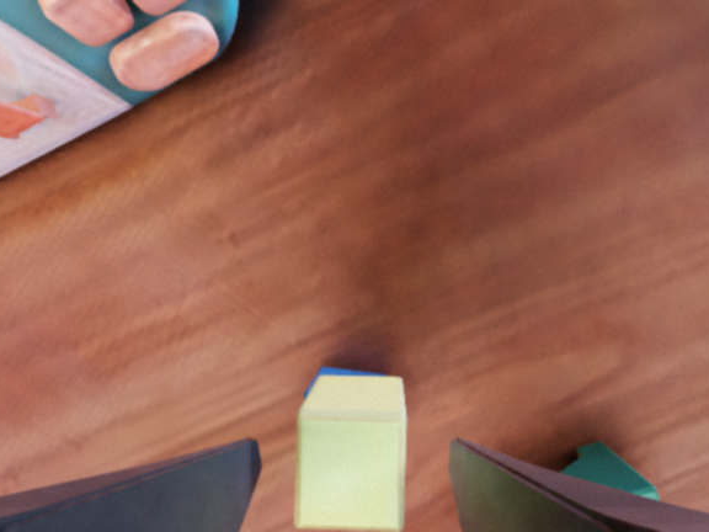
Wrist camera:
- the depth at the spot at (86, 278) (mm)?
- About 157 mm from the camera.
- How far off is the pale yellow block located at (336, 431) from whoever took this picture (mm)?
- It's about 86 mm away.
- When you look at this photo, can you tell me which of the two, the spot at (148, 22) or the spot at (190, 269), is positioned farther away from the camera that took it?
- The spot at (190, 269) is the more distant one.
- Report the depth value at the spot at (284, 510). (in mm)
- It's 150 mm away.
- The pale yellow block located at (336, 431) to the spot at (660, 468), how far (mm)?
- Close to 150 mm.
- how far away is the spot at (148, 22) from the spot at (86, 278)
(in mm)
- About 107 mm.
